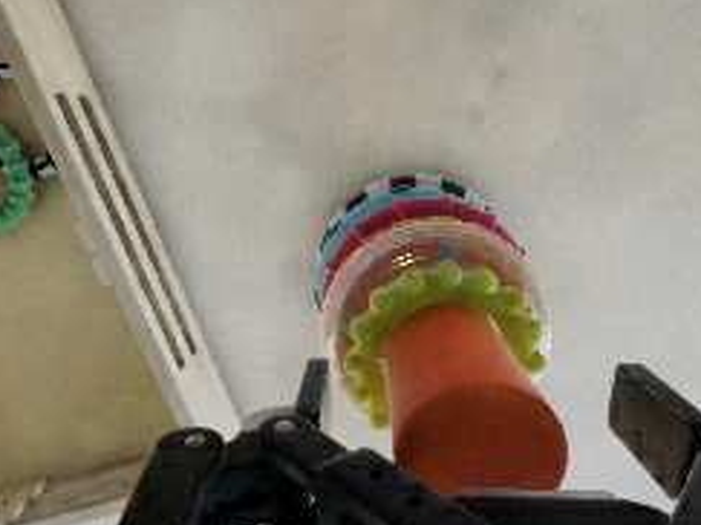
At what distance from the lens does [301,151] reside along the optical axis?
288mm

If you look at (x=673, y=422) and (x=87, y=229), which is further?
(x=87, y=229)

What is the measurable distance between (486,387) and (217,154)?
0.736 ft

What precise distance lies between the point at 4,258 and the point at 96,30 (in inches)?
5.46

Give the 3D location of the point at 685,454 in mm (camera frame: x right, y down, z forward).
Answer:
(79, 46, 118)

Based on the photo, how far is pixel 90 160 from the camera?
10.12 inches

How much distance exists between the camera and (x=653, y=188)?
0.943 feet

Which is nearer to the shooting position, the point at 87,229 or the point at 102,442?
the point at 87,229

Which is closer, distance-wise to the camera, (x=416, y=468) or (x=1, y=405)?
(x=416, y=468)

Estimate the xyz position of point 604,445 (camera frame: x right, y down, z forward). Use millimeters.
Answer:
(162, 119, 322)

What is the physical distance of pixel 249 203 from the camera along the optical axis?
29.5cm

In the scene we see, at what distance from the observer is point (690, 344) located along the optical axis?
0.306 m

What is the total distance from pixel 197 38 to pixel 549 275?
23.0 centimetres

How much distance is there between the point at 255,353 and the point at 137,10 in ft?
0.640

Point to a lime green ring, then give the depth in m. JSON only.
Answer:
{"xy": [373, 324], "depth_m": 0.167}

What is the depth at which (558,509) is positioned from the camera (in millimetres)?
88

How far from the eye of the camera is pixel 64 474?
0.332m

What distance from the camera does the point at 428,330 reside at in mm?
147
